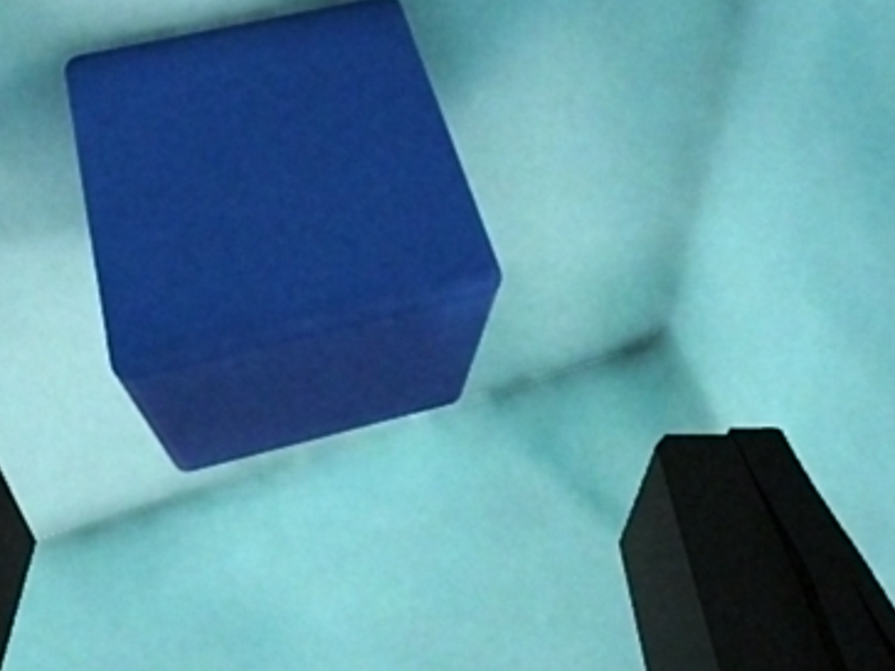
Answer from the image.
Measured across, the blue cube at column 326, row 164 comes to 1.3 in.
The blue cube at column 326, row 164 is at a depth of 3.3 in.
